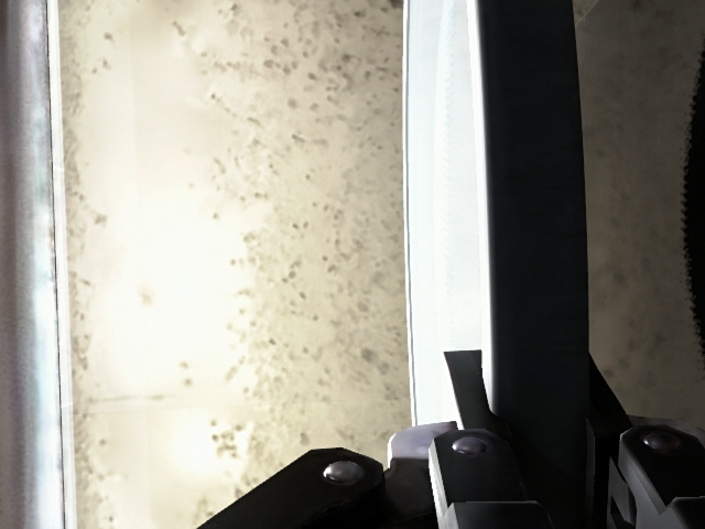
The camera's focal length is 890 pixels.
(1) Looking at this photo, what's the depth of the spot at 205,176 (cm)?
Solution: ~57.5 centimeters
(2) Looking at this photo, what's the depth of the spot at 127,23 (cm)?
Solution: ~57.9 centimeters
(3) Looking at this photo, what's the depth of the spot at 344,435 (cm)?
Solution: ~56.7 centimeters
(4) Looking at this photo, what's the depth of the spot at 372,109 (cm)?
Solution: ~57.7 centimeters
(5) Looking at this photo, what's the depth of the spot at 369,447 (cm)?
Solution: ~56.7 centimeters
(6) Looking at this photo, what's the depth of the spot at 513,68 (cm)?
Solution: ~13.9 centimeters
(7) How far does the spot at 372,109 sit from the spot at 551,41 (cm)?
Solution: ~44.3 centimeters
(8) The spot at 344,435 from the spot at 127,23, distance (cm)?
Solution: ~30.1 centimeters
